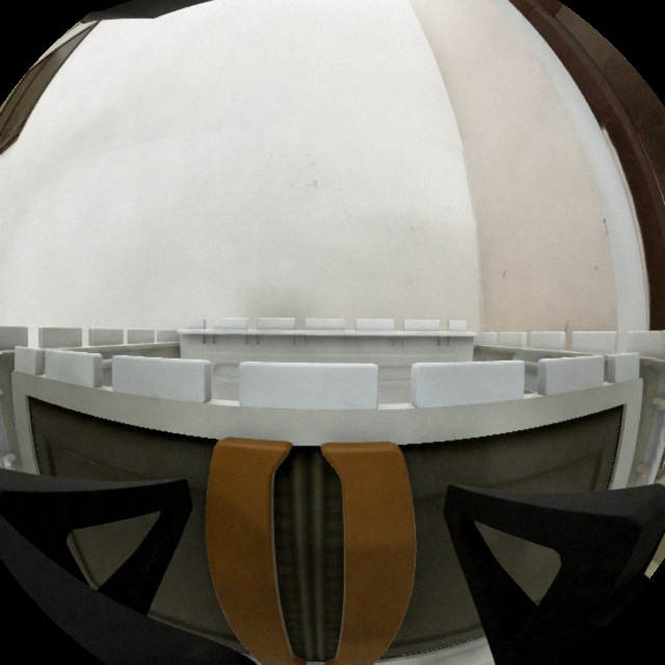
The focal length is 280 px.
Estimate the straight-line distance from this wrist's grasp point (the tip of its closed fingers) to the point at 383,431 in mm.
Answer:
40

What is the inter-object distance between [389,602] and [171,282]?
21.49 inches

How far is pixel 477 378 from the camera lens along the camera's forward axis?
0.105 m

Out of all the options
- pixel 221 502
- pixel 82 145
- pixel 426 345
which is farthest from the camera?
pixel 82 145

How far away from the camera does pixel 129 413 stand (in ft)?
0.339

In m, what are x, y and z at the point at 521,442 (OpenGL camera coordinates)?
(0.090, -0.053, -0.104)

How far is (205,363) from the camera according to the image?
107mm

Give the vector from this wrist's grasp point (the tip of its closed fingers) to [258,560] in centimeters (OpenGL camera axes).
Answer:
(-2.6, -3.8, -0.4)

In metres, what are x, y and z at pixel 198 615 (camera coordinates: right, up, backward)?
(-0.086, -0.182, -0.095)

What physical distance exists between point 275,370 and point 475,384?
0.272 ft

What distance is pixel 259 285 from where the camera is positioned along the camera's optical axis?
1.521ft

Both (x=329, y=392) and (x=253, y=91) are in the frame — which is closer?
(x=329, y=392)

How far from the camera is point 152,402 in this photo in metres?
0.104

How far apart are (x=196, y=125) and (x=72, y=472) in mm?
685

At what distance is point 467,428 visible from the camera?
4.08 inches

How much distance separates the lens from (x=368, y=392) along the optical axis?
0.105m

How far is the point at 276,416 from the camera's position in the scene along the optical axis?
0.104 metres

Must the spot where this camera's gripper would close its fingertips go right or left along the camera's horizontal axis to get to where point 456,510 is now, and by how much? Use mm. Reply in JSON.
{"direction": "right", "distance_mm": 49}

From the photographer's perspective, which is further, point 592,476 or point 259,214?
point 259,214

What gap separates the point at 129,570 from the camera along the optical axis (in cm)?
4.6

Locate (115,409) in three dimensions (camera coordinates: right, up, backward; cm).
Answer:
(-10.7, -3.8, -10.3)

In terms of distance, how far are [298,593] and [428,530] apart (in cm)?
7.5

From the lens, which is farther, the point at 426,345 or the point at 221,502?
the point at 426,345

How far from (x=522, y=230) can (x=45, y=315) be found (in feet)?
3.455

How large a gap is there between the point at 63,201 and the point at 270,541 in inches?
36.12

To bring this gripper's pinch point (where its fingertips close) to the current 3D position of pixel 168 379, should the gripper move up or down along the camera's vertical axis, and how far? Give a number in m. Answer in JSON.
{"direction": "up", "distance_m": 0.043}

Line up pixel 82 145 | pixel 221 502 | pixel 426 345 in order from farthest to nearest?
pixel 82 145
pixel 426 345
pixel 221 502
